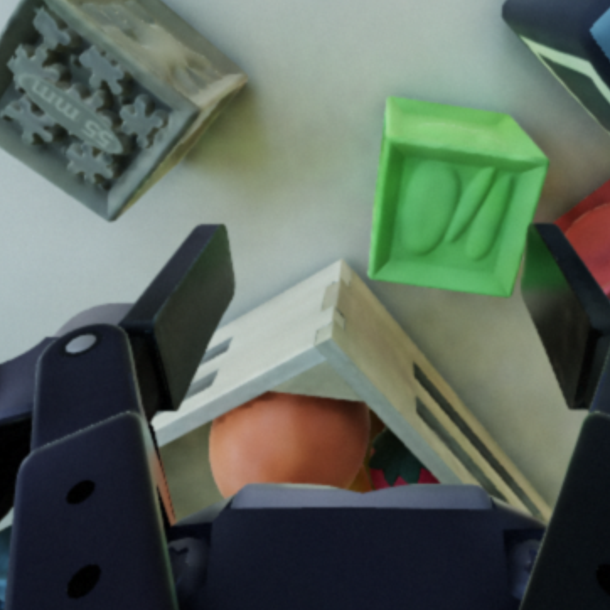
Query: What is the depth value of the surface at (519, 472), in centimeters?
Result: 30.3 centimeters.
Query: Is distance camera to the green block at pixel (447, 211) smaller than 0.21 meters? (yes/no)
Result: Yes.
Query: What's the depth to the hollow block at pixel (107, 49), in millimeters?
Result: 128 millimeters.
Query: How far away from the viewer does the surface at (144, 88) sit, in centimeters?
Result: 13.7 centimeters.
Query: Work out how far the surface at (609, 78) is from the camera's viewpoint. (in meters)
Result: 0.085 meters.
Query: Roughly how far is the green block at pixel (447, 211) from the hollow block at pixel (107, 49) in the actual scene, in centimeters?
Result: 11.5 centimeters.
